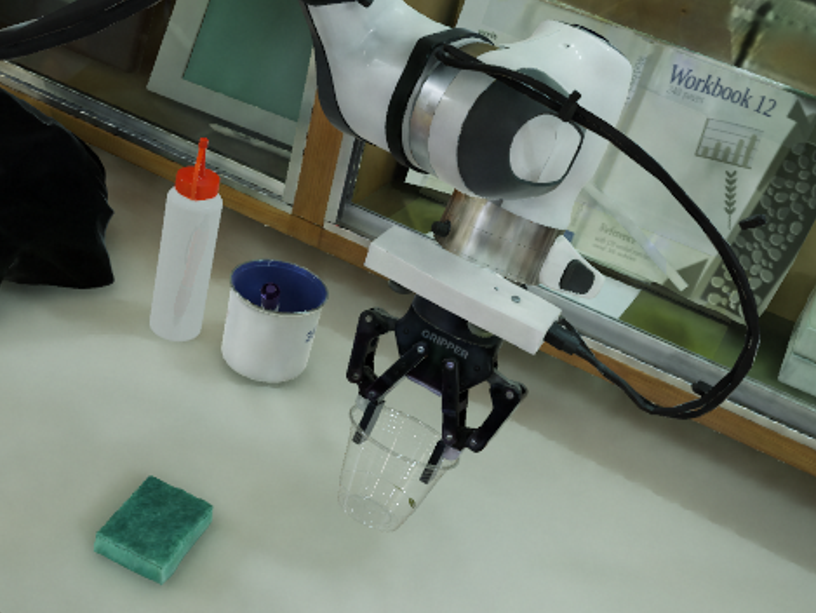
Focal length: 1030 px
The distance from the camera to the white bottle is 998 mm.
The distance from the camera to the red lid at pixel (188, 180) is 960 mm.
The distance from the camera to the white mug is 985 mm.
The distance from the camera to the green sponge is 780 mm.
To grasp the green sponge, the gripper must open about 63 mm.
